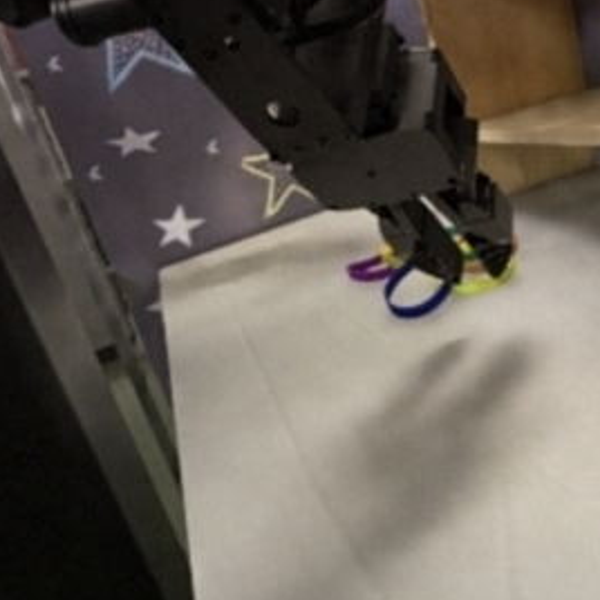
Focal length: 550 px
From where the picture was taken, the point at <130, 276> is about 90cm away.
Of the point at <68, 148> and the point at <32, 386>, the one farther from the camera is the point at <68, 148>.
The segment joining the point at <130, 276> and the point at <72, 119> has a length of 26cm.
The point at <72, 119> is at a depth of 87cm.
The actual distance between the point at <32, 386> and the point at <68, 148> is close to 62cm.
